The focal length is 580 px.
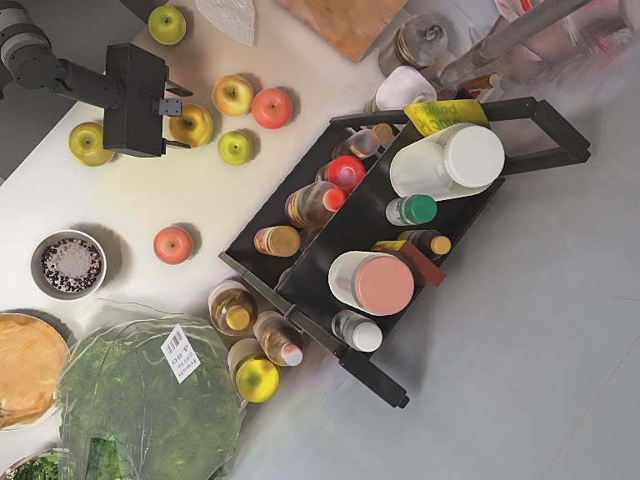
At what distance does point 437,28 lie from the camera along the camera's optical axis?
1046 mm

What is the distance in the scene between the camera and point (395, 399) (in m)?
0.585

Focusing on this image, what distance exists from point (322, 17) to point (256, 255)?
1.530ft

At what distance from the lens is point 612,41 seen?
823 mm

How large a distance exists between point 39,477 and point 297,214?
615 mm

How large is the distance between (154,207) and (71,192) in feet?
0.487

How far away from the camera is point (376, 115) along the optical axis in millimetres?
955

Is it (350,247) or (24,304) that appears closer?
(350,247)

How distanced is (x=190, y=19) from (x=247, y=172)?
0.307m

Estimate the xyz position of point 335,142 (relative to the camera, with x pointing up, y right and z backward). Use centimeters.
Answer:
(19.1, 3.0, -114.0)

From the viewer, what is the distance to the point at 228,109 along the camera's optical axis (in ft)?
3.452

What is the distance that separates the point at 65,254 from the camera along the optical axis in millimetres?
1020

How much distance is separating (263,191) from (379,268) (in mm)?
515

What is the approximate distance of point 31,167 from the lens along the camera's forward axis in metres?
1.040

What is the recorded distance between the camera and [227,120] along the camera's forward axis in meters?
1.111

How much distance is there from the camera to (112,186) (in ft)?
3.504

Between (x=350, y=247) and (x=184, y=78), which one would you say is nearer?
(x=350, y=247)

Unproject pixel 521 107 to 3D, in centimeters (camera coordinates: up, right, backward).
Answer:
(14.5, 21.9, -63.0)

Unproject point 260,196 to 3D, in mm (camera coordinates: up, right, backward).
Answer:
(85, -116, -1124)

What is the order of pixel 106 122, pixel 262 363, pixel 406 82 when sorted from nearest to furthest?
pixel 106 122 < pixel 262 363 < pixel 406 82

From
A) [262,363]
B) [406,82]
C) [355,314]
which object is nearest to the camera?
[355,314]

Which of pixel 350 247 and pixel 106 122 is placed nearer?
pixel 350 247
